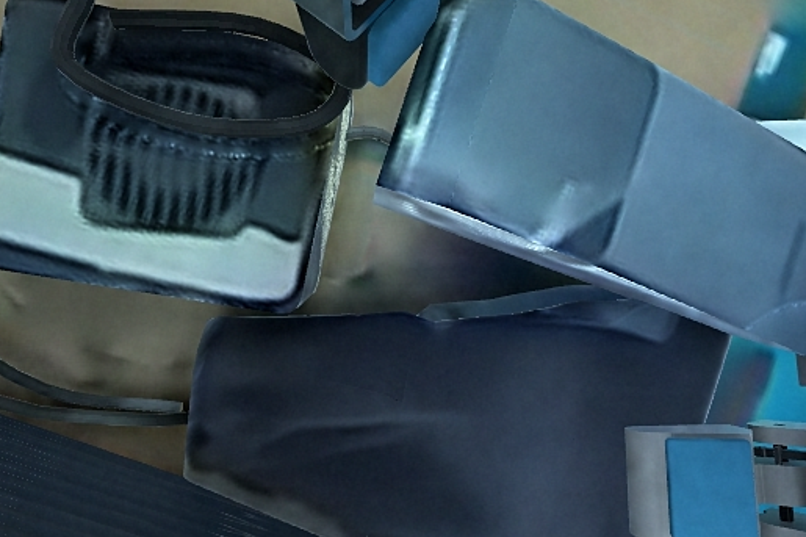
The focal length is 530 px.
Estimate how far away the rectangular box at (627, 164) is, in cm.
13.8
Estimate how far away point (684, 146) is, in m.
0.129
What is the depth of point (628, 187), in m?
0.125
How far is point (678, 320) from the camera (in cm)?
18.0
